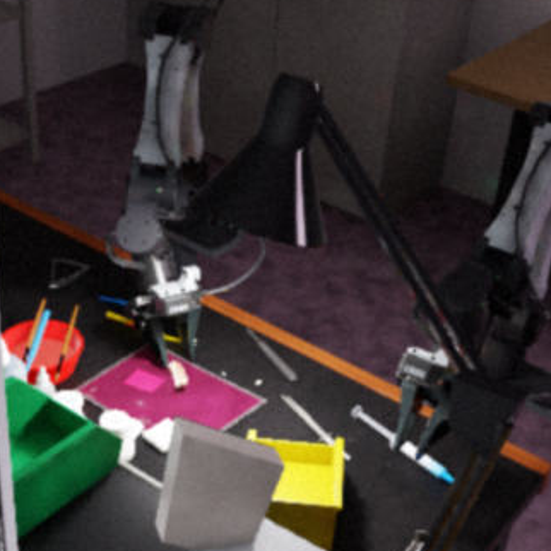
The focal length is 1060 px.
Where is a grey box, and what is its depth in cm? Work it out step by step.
Pixel: (231, 500)
Opposite edges: (164, 476), (266, 509)
Apparent span = √((266 - 164)² + (509 - 476)²) = 107 px
Real span ≈ 9.2 cm
Depth = focal length · real span / apparent span = 1060 · 9.2 / 107 = 91.1 cm
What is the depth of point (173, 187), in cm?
149.8
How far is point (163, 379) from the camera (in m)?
1.49
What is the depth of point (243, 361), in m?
1.55
